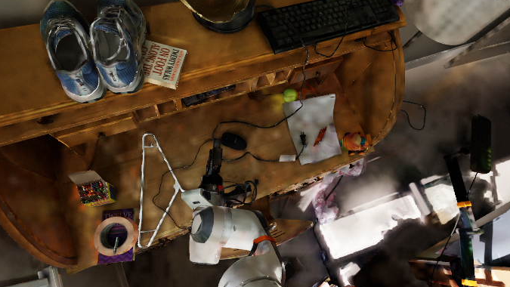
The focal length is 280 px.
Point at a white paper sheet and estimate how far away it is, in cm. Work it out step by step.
Pixel: (317, 115)
Edges: (309, 98), (321, 160)
Apparent size = sqrt((321 - 309)^2 + (160 - 98)^2) = 63 px
Actual size: about 27.4 cm
Distance from the camera = focal length * actual size / apparent size = 280 * 27.4 / 63 = 121.8 cm
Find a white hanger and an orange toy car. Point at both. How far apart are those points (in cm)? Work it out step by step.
White hanger: pixel (176, 186), depth: about 101.8 cm
Orange toy car: pixel (350, 142), depth: about 116.8 cm
Gap across the image: about 70.0 cm
Depth gap = 116.8 - 101.8 = 15.0 cm
Straight-line distance = sqrt(gap across the image^2 + depth gap^2) = sqrt(70.0^2 + 15.0^2) = 71.6 cm
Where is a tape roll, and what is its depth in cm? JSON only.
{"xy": [134, 236], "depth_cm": 87.0}
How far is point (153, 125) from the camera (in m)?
1.074
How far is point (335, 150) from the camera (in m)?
1.189
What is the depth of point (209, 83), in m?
0.764
